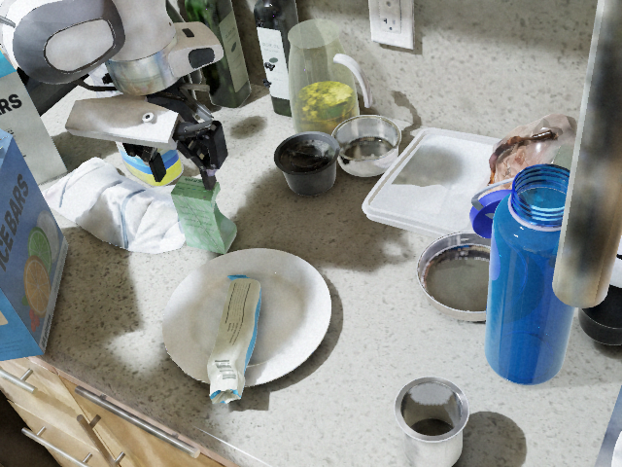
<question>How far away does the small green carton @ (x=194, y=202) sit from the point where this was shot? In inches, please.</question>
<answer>39.4 inches</answer>
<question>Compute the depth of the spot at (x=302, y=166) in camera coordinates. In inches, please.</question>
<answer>43.2 inches</answer>
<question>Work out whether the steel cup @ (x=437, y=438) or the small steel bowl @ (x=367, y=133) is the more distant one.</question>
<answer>the small steel bowl</answer>
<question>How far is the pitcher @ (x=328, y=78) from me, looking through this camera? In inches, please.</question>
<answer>43.7 inches</answer>
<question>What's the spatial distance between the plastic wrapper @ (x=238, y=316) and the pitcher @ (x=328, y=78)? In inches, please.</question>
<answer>15.7 inches</answer>
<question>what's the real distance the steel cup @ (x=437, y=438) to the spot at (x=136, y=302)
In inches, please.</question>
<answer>18.8 inches</answer>
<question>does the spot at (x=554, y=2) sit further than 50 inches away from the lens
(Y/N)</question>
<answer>N</answer>
